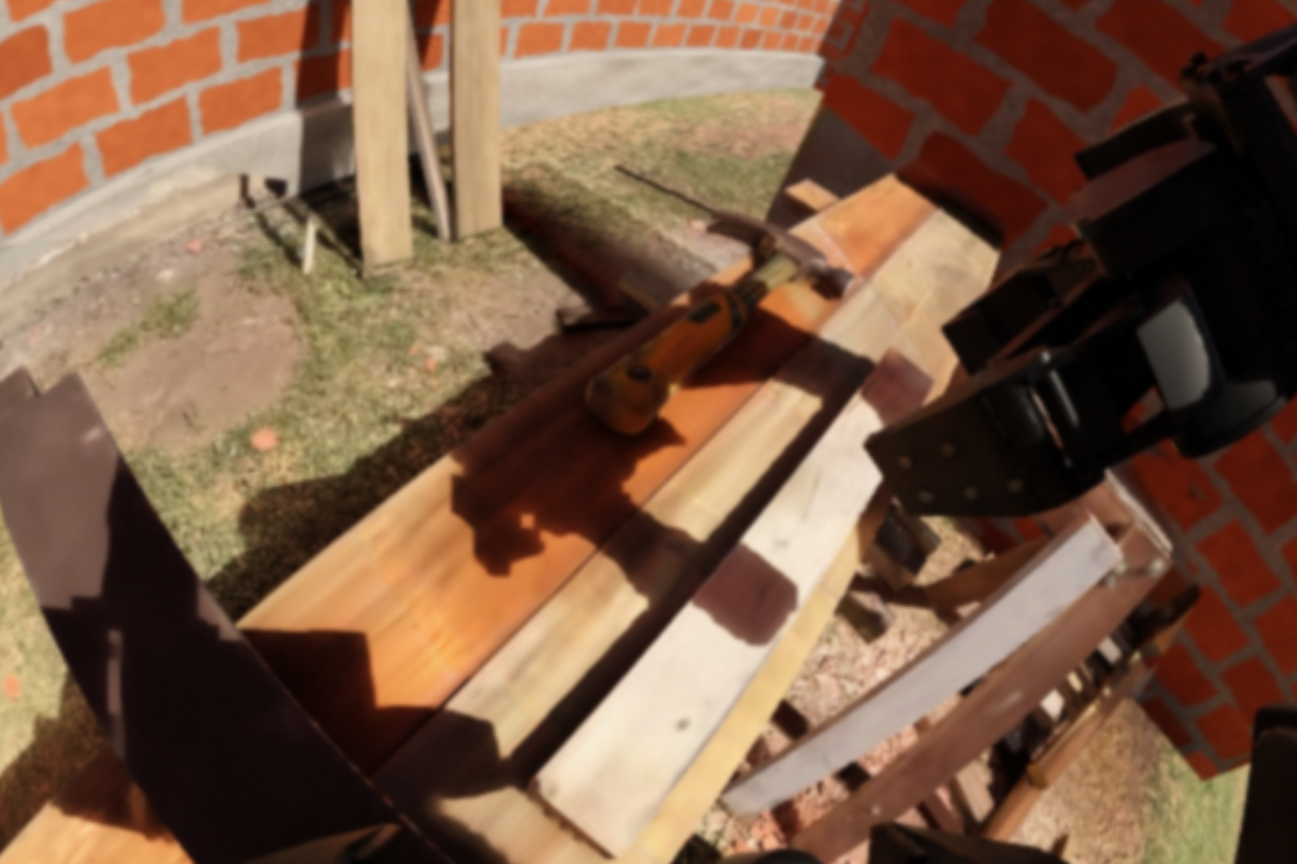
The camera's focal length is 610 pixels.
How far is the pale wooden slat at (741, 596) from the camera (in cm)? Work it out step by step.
Actual size ≈ 4.7 cm
Endpoints: (712, 572), (784, 632)
Size in pixels = √((784 − 712)² + (632 − 572)²) = 94 px
Distance = focal length × actual size ÷ size in pixels = 610 × 4.7 ÷ 94 = 30.5 cm
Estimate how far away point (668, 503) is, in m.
0.344
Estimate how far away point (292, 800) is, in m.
0.160
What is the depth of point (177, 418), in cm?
101.3
